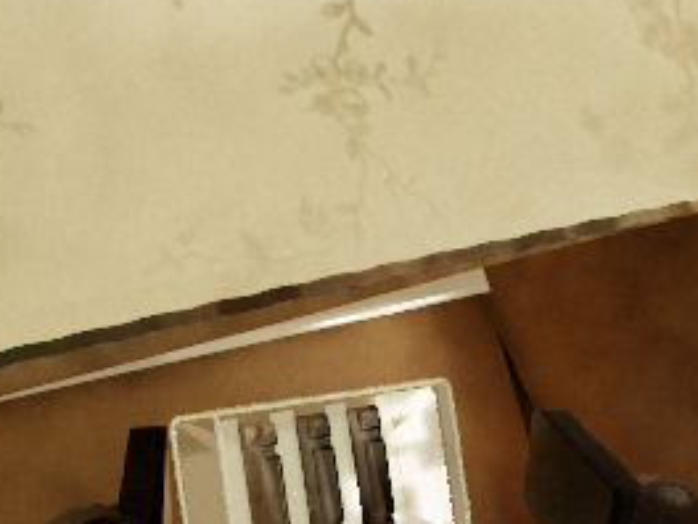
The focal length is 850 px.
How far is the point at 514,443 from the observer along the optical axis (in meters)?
0.226

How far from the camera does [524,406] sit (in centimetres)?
23.0

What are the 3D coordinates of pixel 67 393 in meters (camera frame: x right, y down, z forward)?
(-0.071, 0.033, 0.204)

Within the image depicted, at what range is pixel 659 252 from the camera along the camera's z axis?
0.157 metres

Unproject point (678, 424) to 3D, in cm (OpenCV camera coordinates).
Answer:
(6.9, 3.2, 16.5)

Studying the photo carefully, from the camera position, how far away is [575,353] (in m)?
0.198

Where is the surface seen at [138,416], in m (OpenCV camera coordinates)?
(-0.053, 0.039, 0.206)

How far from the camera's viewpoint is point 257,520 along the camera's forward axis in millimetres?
199

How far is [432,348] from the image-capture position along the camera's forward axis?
22.7 centimetres

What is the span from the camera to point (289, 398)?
215 mm

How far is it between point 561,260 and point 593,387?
0.031m

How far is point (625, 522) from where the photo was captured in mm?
134

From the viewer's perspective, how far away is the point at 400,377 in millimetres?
223
